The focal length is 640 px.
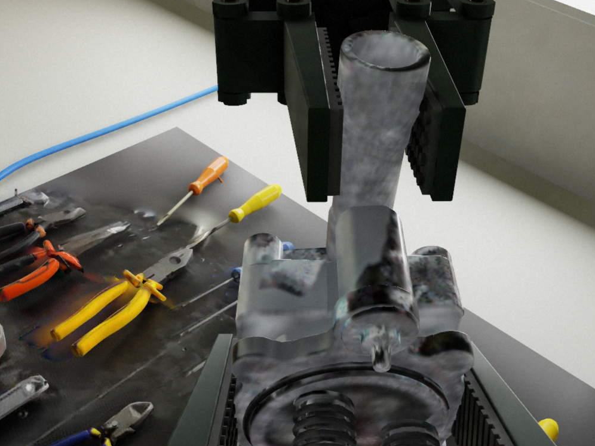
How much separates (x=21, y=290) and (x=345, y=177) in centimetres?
63.6

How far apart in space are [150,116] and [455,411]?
967mm

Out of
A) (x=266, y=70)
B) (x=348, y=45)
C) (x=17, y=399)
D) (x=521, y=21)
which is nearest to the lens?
(x=348, y=45)

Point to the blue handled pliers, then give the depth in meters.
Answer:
(128, 423), 0.614 meters

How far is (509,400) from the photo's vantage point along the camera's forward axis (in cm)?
15.9

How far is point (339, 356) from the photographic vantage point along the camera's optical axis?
15.8cm

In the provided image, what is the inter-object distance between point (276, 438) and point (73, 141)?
891 mm

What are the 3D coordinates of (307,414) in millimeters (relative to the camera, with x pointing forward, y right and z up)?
(162, 3, -48)

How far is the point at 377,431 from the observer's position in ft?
0.588

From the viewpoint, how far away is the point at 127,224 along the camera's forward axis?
0.835 metres

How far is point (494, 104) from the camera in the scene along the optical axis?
1090mm

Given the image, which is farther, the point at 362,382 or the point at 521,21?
the point at 521,21

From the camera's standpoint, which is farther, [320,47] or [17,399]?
[17,399]

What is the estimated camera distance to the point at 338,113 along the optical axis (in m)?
0.139

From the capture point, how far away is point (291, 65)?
178 millimetres

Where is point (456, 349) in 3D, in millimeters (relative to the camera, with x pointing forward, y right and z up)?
(159, 39, -31)

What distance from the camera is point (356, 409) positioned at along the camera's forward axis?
0.170 meters

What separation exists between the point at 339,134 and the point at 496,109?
3.345ft
